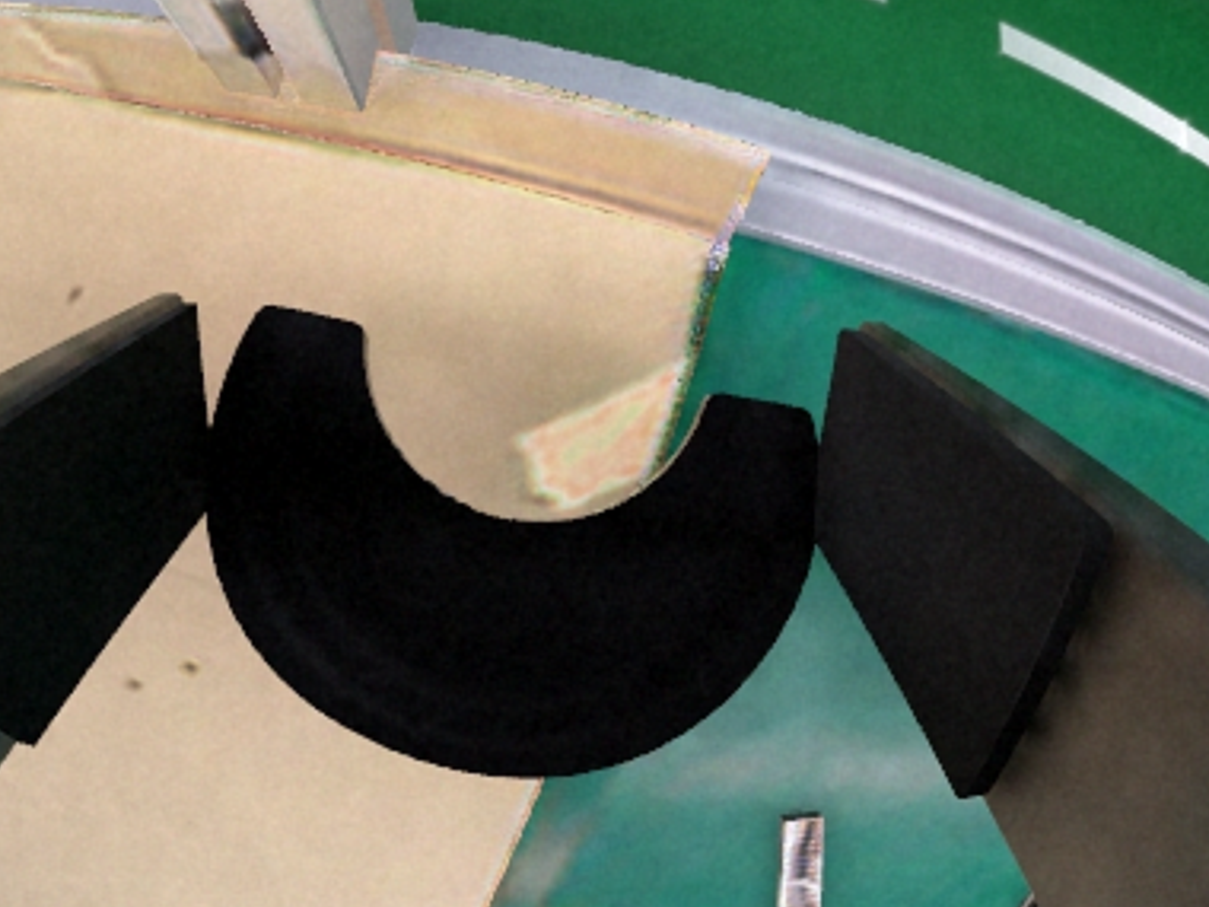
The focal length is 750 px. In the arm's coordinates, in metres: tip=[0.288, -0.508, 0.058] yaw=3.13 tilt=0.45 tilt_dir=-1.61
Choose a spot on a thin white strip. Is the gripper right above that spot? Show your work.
Thin white strip: pixel (803, 899)
Where the gripper would land: (513, 436)
Error right in the image ~ 0.093 m
Error up in the image ~ -0.136 m
Image right, in the arm's axes = (cos(yaw), sin(yaw)) = (cos(3.13), sin(3.13)) = (-1.000, 0.012)
Image up, in the arm's axes = (-sin(yaw), cos(yaw)) = (-0.012, -1.000)
Move = error right * image right + error up * image up = 0.093 * (-1.000, 0.012) + (-0.136) * (-0.012, -1.000) = (-0.091, 0.137) m
Goal = tip + move = (0.288, -0.508) + (-0.091, 0.137) = (0.197, -0.371) m
Distance to move = sqrt((-0.091)**2 + 0.137**2) = 0.164 m
Lined up (within 0.02 m)? 0.164 >= 0.02, so no
